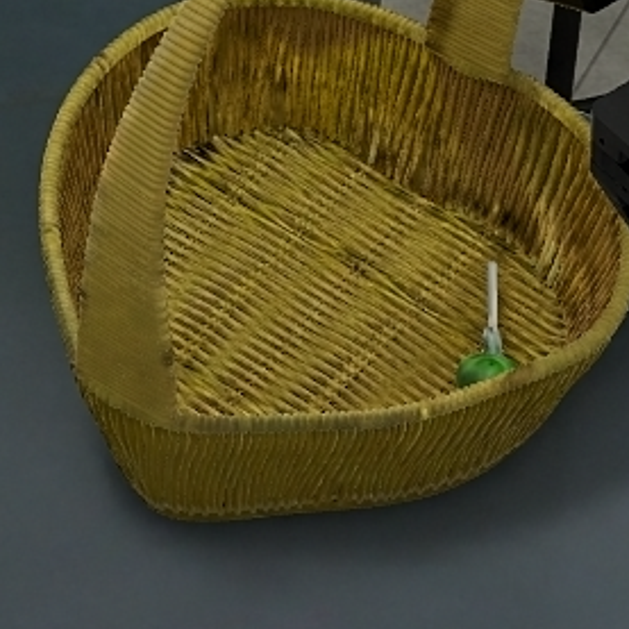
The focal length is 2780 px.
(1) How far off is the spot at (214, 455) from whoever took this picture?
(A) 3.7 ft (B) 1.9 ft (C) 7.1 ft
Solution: A
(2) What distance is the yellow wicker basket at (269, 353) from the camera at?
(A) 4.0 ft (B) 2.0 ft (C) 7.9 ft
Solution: A
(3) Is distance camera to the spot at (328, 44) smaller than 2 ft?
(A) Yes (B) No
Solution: B
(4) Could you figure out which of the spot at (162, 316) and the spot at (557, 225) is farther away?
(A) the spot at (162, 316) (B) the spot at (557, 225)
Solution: B
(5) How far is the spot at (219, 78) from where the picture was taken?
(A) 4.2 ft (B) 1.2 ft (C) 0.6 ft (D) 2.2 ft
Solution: A
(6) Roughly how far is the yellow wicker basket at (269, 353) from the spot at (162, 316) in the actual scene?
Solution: 0.6 ft
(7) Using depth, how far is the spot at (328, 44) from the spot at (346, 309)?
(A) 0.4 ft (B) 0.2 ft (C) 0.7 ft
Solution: A
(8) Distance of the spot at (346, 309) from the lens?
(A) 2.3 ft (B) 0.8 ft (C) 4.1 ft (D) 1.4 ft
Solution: C
